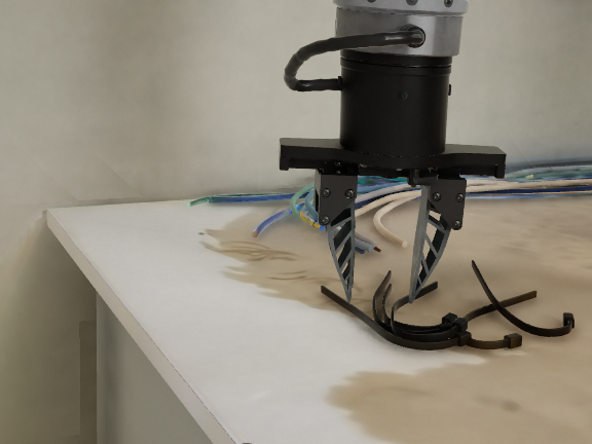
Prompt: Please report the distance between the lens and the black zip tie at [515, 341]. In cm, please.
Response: 58.7 cm

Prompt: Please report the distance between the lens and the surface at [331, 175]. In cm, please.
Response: 57.4 cm

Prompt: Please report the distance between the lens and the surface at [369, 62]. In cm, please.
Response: 54.6 cm

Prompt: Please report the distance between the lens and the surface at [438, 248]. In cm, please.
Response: 60.2 cm

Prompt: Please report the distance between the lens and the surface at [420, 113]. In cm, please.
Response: 55.2 cm

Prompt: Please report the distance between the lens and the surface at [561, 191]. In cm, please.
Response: 100.5 cm

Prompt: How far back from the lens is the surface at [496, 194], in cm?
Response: 97.4 cm

